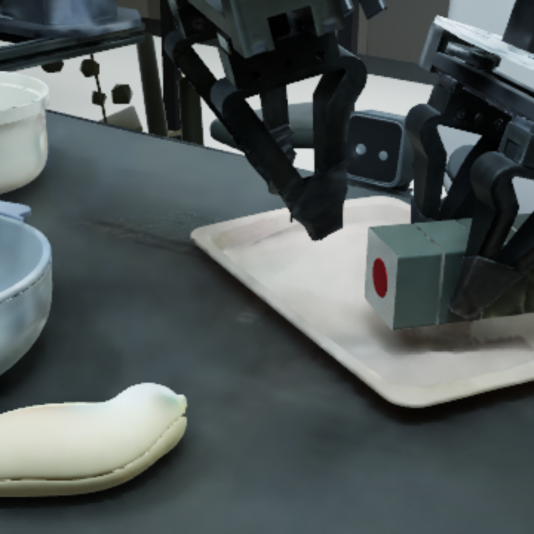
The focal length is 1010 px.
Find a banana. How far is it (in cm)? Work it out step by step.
Position in the image: (122, 438)
Edges: (53, 403), (72, 494)
Size in the image = √((72 − 53)² + (494 − 403)²) = 93 px
True size ≈ 3.3 cm
Distance = focal length × true size / size in the image = 1010 × 3.3 / 93 = 35.8 cm
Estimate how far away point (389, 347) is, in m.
0.471
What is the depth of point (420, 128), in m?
0.464
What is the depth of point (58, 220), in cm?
59.9
